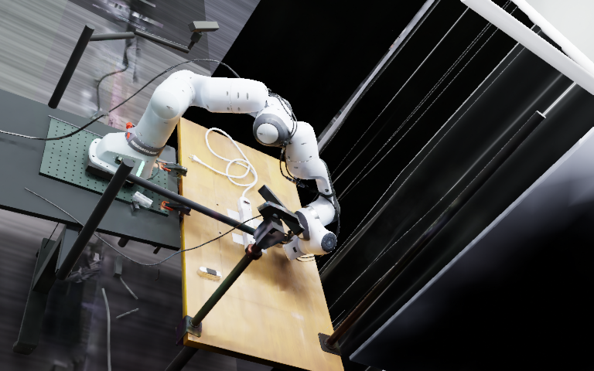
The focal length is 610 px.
Query: So is the white power cord at column 199, row 161 further from the camera than 4 meters, would you say? Answer yes or no.
Result: no
Query: So is the small silver bar at column 216, row 275 further from the camera than 4 meters, would you say? Answer yes or no.
Result: no
Query: So is the surface at column 33, row 366 further from the camera than 4 meters, would you say? Answer yes or no.
Result: no
Query: So is the surface at column 298, row 202 further from the camera than 1 meter, would you say? Answer yes or no.
Result: yes
